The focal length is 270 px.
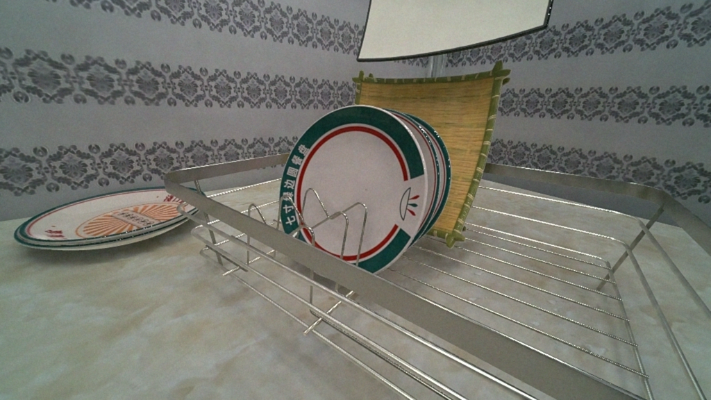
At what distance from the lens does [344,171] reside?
29.2 cm

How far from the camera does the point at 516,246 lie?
0.382 meters

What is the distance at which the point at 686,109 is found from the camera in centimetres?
49.1

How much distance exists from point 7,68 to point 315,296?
0.523 metres

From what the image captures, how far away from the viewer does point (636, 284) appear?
309mm

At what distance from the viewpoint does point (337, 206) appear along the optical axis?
29.1cm

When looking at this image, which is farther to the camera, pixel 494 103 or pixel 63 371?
pixel 494 103

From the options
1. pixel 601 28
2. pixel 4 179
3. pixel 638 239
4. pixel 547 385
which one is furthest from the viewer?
pixel 601 28

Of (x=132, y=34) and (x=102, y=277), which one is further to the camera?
(x=132, y=34)

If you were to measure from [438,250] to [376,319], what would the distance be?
0.833 ft

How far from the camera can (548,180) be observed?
326 mm

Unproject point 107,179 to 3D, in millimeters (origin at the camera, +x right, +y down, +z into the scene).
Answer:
(-426, -35, 457)

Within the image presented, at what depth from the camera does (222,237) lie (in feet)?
1.227

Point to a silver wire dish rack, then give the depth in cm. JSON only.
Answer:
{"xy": [532, 364], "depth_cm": 8.4}

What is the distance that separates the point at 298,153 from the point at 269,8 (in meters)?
0.411

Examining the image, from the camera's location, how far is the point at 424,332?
23.1 centimetres

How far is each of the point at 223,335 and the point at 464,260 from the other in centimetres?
28.1

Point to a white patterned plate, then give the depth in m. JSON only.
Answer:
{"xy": [80, 223], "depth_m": 0.374}

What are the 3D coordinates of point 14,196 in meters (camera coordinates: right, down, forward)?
(-0.509, -0.005, 0.398)
